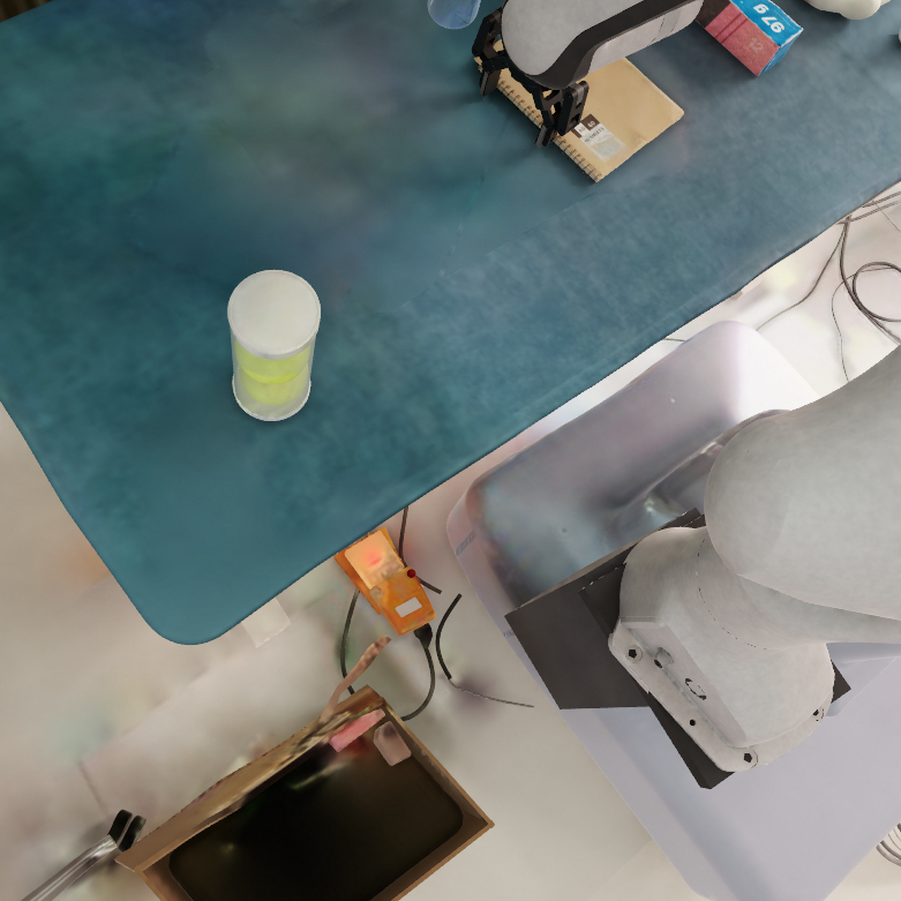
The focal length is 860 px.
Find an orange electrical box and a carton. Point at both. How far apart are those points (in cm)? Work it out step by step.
Orange electrical box: pixel (395, 586), depth ≈ 144.8 cm
Carton: pixel (357, 826), depth ≈ 99.2 cm
Offset across the image ≈ 19.4 cm
Depth offset = 144.8 − 99.2 = 45.6 cm
Straight-line distance = √(offset across the image² + depth offset²) = √(19.4² + 45.6²) = 49.6 cm
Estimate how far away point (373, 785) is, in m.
1.008
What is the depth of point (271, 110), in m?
0.978
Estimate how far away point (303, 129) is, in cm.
97.3
